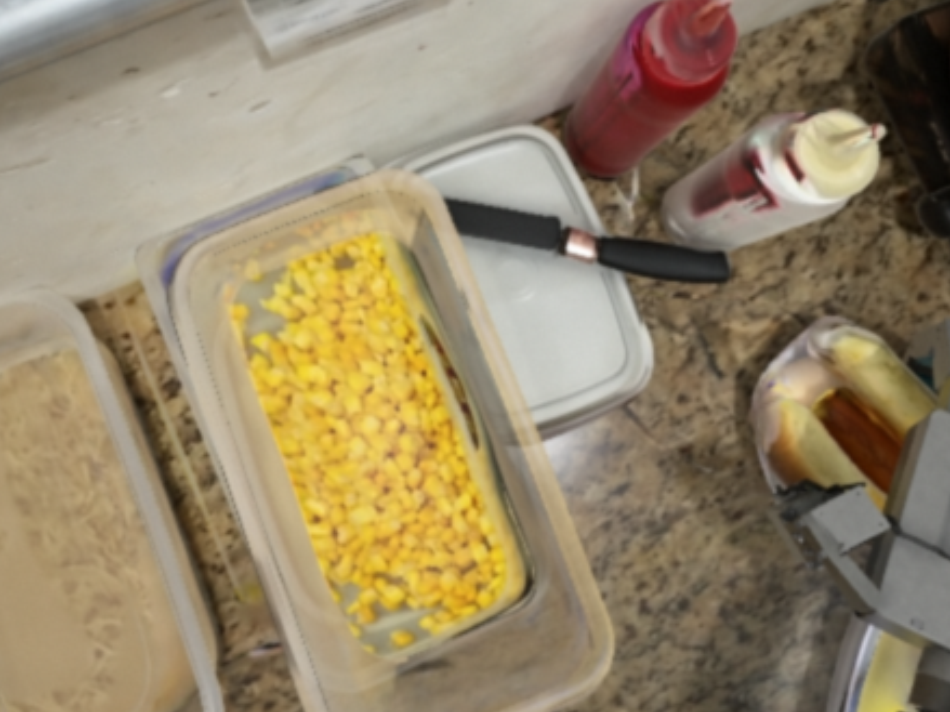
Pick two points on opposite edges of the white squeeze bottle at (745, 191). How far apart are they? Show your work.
Physical span: about 6.1 cm
Endpoints: (723, 149), (769, 235)
Apparent span = sqrt((769 - 723)^2 + (235 - 149)^2) = 98 px
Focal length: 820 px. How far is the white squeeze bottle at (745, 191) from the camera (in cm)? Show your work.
Depth = focal length * physical span / apparent span = 820 * 6.1 / 98 = 51.0 cm
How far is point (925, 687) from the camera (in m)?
0.390
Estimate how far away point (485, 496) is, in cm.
48.4
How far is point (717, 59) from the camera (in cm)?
42.7
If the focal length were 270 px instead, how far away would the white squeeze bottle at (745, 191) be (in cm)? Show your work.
Depth = focal length * physical span / apparent span = 270 * 6.1 / 98 = 16.8 cm
